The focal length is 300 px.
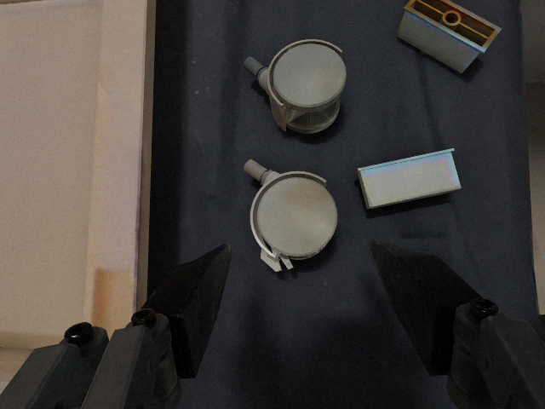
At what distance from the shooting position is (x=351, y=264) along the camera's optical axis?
0.184 metres

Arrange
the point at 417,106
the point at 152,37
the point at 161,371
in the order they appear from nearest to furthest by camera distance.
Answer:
the point at 161,371
the point at 152,37
the point at 417,106

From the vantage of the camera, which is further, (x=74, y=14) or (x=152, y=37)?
(x=74, y=14)

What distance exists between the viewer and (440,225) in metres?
0.186

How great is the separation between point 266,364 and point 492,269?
5.80 inches

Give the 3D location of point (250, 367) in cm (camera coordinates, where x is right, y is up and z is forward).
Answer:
(-1.3, -9.7, 17.6)

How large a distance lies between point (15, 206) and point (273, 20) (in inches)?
8.83

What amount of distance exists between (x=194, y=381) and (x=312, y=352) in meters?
0.073

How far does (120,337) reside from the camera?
0.180ft

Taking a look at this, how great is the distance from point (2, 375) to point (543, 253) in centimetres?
74.8

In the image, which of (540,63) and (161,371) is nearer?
(161,371)

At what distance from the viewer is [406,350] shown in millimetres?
172

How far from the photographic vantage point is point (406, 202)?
0.622ft

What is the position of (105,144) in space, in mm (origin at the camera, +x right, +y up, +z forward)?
(-88, 32, 157)

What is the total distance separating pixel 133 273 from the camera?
0.145 m

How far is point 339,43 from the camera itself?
21.6 cm

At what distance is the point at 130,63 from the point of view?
16.3 cm
